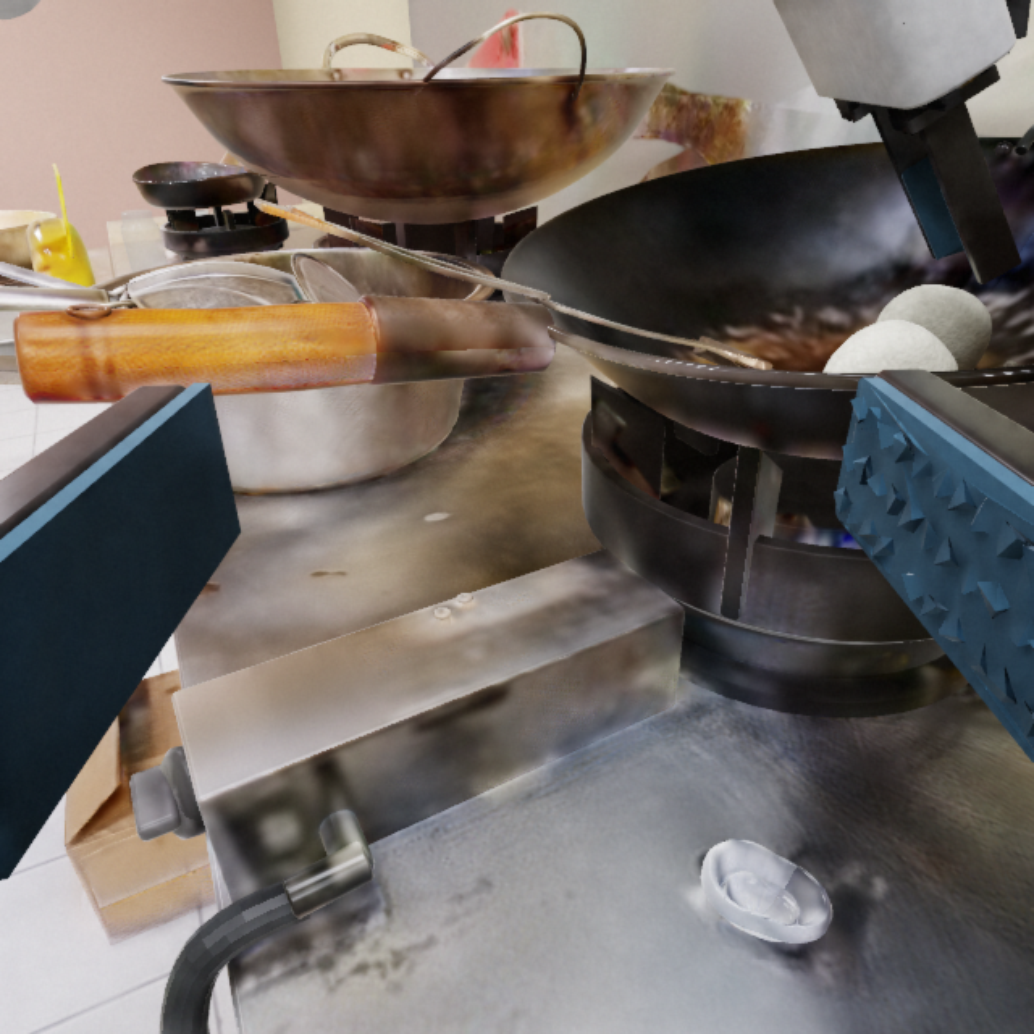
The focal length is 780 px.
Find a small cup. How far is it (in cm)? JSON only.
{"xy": [792, 892], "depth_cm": 32.0}
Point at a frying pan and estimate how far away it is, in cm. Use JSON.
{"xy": [209, 183], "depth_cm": 118.9}
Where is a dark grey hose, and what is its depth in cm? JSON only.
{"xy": [269, 908], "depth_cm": 30.3}
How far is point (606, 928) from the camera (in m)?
0.33
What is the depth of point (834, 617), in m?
0.38
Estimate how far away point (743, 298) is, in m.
0.55
